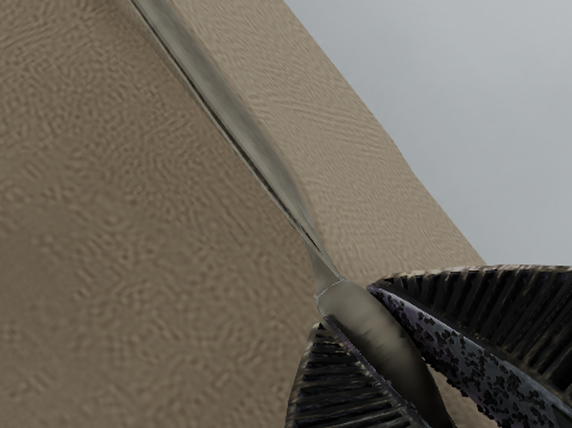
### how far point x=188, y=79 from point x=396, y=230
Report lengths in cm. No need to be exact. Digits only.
6

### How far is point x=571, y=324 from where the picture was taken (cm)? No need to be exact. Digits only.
43

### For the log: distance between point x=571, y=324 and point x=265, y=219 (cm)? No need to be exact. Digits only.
23

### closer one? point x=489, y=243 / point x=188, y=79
point x=188, y=79

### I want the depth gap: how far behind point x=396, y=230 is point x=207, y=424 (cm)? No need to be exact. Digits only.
11

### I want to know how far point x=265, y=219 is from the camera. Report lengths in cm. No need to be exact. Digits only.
65

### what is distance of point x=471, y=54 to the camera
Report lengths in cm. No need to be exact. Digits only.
67

